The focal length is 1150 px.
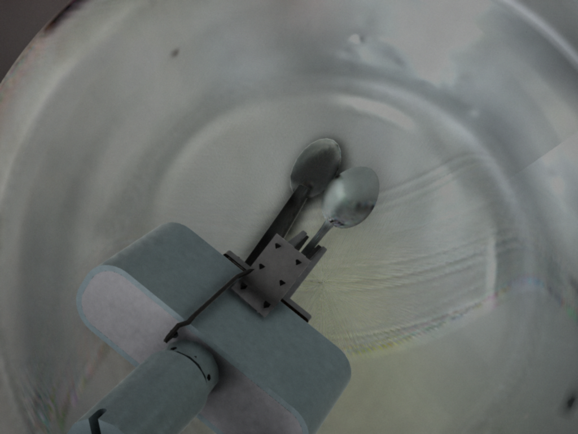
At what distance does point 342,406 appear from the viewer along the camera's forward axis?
0.86 m

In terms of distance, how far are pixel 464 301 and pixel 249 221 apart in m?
0.17

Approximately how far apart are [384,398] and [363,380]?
21 mm

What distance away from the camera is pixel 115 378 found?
0.85m

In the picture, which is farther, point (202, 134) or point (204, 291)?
point (202, 134)

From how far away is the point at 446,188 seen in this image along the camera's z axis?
0.88 m

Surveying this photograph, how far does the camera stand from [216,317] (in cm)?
66.7

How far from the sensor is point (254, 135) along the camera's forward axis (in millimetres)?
892

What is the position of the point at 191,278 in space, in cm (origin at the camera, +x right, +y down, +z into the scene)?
(-5.8, 3.7, 68.3)

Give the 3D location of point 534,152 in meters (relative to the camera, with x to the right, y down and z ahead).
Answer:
(0.180, -0.047, 0.848)

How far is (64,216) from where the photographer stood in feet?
2.72

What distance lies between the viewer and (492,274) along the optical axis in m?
0.87

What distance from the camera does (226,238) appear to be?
88.0cm

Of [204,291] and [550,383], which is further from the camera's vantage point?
[550,383]

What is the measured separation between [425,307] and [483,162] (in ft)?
0.39

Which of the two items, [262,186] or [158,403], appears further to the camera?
[262,186]
